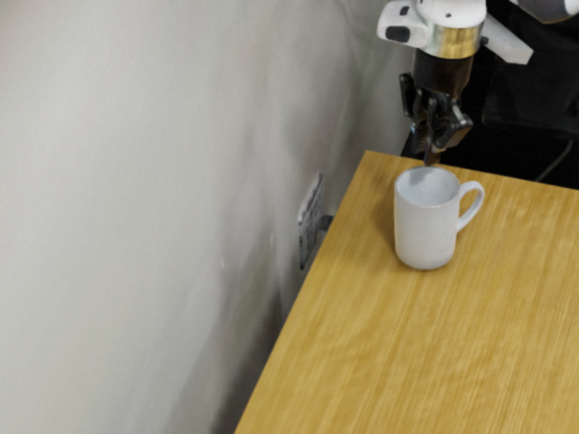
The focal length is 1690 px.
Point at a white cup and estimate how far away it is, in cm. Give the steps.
Location: (431, 226)
Edges: (409, 265), (447, 170)
Size in the image = √((447 − 409)² + (265 − 170)²) = 102 px
Actual size ≈ 14.2 cm
Distance from the camera = focal length × actual size / size in the image = 1690 × 14.2 / 102 = 235.3 cm
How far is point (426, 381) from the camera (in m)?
2.19
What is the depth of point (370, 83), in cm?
321.0
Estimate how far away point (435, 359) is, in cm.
221.9
